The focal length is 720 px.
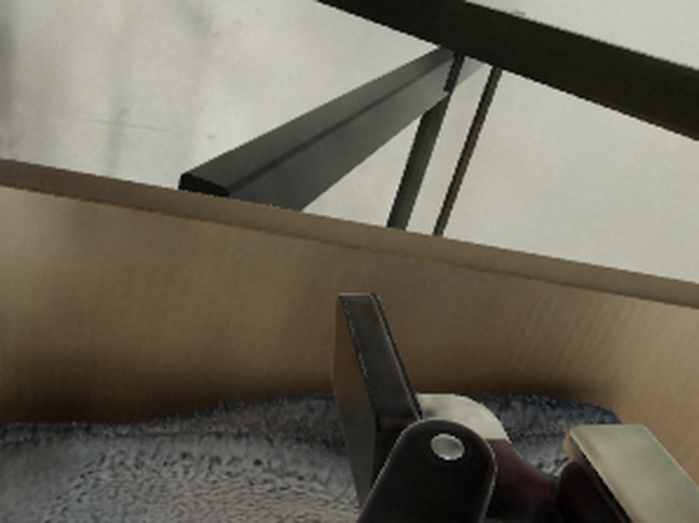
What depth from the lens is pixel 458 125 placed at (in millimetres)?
923

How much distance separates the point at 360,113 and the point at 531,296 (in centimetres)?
12.5

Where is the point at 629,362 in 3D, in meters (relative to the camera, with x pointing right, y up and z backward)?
(0.070, -0.025, -0.202)

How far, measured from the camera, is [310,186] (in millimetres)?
256

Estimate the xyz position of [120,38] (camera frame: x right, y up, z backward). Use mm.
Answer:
(-270, 263, -796)

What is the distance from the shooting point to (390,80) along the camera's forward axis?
1.143 ft

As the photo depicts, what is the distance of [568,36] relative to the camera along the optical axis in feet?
1.335

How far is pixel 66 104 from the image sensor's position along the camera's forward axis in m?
0.822

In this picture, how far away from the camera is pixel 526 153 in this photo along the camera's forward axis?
95.7 cm

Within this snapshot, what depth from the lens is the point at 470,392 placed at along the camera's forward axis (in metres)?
0.200

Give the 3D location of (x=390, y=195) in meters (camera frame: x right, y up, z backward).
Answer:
(0.047, 0.087, -0.956)

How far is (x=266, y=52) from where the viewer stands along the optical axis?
2.741 ft

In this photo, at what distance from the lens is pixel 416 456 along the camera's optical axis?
9.5 cm
